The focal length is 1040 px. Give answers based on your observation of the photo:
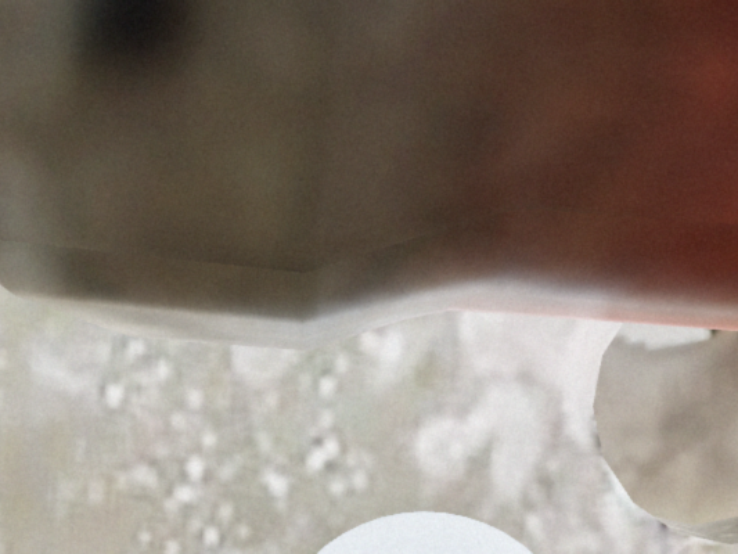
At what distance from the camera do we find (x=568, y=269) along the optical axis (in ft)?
0.231

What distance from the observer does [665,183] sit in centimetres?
6.5

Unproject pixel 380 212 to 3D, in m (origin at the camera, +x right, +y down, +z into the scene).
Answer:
(0.001, -0.004, 0.060)

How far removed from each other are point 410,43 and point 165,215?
0.056 feet

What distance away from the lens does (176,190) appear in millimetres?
58

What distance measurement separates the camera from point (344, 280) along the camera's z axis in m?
0.062

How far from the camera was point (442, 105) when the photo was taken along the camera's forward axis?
0.200 feet

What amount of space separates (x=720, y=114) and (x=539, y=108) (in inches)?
0.43

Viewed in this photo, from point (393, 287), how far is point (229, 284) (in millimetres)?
11

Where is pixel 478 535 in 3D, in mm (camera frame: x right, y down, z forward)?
(10, 25, 100)

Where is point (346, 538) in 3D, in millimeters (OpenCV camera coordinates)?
(-2, 27, 107)

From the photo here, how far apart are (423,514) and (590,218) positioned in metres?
0.052

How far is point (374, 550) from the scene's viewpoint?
0.303ft

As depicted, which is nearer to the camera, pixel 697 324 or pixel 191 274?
pixel 191 274

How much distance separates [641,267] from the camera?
0.070 meters

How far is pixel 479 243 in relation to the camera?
0.067 metres

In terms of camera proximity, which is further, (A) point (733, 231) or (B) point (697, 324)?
(B) point (697, 324)

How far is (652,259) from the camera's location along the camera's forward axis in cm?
6.9
